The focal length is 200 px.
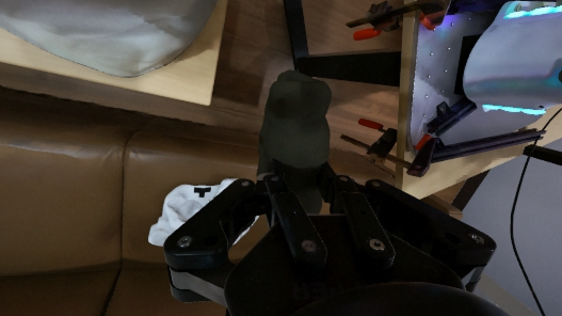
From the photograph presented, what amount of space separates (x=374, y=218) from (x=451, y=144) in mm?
546

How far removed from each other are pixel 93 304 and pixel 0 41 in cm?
78.8

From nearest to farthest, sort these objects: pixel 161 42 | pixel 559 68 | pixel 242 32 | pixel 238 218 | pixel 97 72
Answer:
pixel 238 218 < pixel 559 68 < pixel 161 42 < pixel 97 72 < pixel 242 32

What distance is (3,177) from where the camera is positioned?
489mm

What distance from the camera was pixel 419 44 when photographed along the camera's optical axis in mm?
347

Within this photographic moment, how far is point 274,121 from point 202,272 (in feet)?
0.352

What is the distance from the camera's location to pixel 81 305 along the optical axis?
660 mm

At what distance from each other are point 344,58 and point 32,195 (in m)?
0.990

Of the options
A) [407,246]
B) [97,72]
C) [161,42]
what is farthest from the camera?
[97,72]

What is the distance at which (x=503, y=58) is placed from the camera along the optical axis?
31.3cm

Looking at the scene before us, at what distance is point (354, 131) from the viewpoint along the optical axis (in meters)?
1.378

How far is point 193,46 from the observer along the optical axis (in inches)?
20.10

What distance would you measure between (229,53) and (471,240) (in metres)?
1.054

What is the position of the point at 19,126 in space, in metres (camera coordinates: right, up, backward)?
(-0.679, 0.086, -0.486)

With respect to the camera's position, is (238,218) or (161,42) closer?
(238,218)

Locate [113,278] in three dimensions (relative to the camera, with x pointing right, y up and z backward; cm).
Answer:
(-62.4, -43.7, -74.9)

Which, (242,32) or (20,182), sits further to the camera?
(242,32)

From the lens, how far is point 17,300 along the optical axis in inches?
23.86

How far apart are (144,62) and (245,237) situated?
73.6 cm

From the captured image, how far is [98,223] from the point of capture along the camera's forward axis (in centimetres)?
64.7

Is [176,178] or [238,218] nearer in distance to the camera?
[238,218]

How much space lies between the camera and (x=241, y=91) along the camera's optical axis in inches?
40.18

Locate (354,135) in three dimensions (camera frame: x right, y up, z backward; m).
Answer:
(0.504, 0.173, -1.390)
